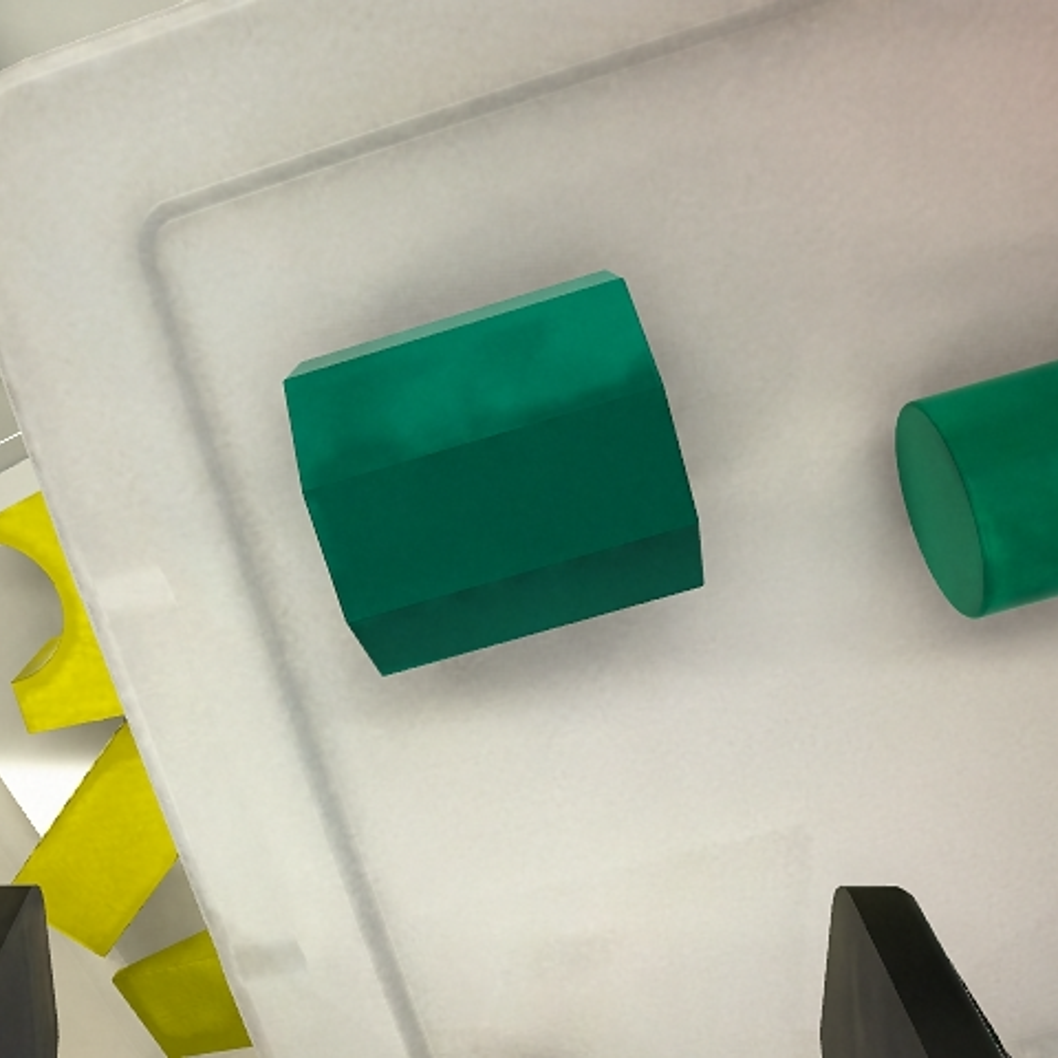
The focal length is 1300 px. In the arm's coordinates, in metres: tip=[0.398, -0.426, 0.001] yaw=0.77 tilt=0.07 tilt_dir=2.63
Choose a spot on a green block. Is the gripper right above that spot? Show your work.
Green block: pixel (560, 494)
Where the gripper would land: (450, 705)
Error right in the image ≈ 0.012 m
Error up in the image ≈ 0.041 m
Image right, in the arm's axes = (cos(yaw), sin(yaw)) = (cos(0.77), sin(0.77)) = (0.718, 0.696)
Image up, in the arm's axes = (-sin(yaw), cos(yaw)) = (-0.696, 0.718)
Move = error right × image right + error up × image up = 0.012 × (0.718, 0.696) + 0.041 × (-0.696, 0.718) = (-0.020, 0.038) m
New position = tip + move = (0.398, -0.426) + (-0.020, 0.038) = (0.378, -0.388) m
Length of the move = √((-0.020)² + 0.038²) = 0.043 m
Lined up (within 0.02 m)? 0.043 ≥ 0.02, so no
